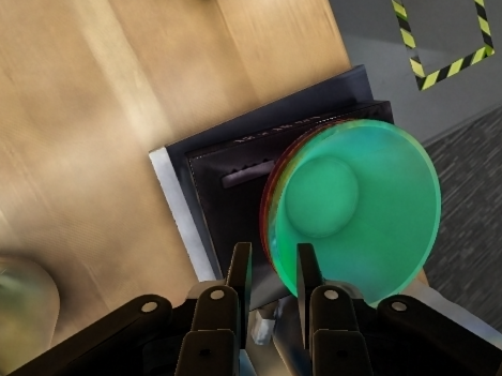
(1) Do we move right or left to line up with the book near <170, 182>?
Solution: left
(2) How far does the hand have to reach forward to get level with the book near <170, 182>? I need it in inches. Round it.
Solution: about 5 inches
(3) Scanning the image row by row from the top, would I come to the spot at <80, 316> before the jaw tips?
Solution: no
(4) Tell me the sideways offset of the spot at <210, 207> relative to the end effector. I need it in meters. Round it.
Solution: 0.05 meters to the left
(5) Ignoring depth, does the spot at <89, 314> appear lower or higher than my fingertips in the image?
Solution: lower
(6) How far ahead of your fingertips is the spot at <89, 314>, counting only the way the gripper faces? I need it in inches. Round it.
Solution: about 5 inches
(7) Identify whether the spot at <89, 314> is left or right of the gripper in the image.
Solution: left
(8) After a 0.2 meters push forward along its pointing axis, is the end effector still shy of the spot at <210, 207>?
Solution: no
